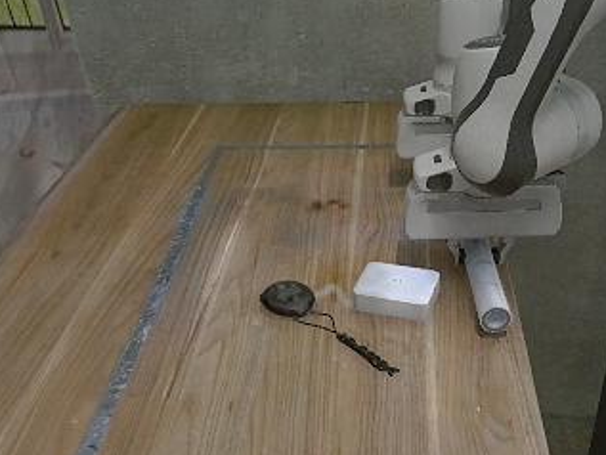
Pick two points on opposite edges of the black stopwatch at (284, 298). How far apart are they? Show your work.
Actual size ~ 6.9 cm
Opposite edges: (260, 298), (314, 298)
Size in the image = 314 - 260 = 54 px
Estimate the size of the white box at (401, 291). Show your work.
Actual size ~ 10.4 cm
Opposite edges: (355, 285), (437, 297)
Size in the image = sqrt((437 - 355)**2 + (297 - 285)**2) = 83 px
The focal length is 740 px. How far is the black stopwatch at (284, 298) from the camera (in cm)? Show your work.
Depth = focal length * actual size / size in the image = 740 * 6.9 / 54 = 94.6 cm
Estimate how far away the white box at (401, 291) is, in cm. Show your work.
Depth = focal length * actual size / size in the image = 740 * 10.4 / 83 = 92.7 cm
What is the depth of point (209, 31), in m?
1.484
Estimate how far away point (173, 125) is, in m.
1.473
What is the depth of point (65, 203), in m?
1.211
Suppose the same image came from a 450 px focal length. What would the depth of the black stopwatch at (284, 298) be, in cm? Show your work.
Depth = focal length * actual size / size in the image = 450 * 6.9 / 54 = 57.5 cm
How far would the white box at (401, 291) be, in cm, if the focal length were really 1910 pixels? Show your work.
Depth = focal length * actual size / size in the image = 1910 * 10.4 / 83 = 239.3 cm
